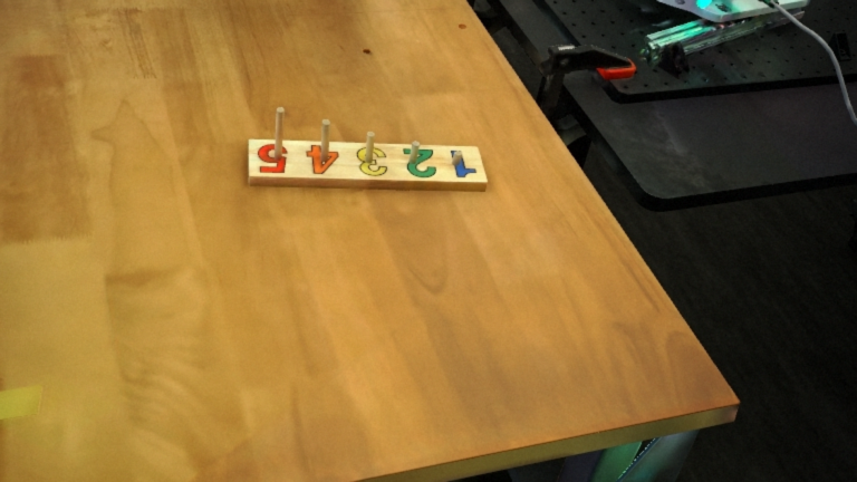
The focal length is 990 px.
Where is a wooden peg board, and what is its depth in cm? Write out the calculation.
Location: (398, 167)
Opposite edges: (247, 146), (479, 152)
Size in the image = sqrt((479 - 247)^2 + (152 - 146)^2) = 232 px
Physical size: about 21.5 cm
Distance from the camera = focal length * physical size / size in the image = 990 * 21.5 / 232 = 91.7 cm
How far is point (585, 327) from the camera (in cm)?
79.8
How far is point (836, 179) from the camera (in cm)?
101.3
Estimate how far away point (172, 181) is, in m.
0.856
